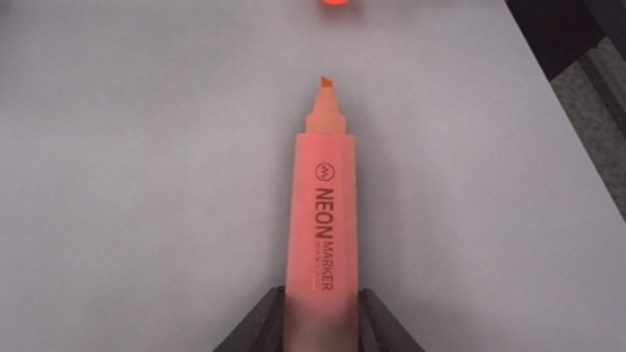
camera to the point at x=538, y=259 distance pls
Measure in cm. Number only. 10.3
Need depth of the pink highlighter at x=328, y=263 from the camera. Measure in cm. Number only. 8.5
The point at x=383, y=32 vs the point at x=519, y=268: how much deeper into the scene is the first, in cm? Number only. 4.3
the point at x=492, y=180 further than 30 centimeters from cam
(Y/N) N
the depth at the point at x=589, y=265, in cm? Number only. 10.3
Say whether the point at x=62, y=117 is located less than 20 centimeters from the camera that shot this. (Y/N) Y
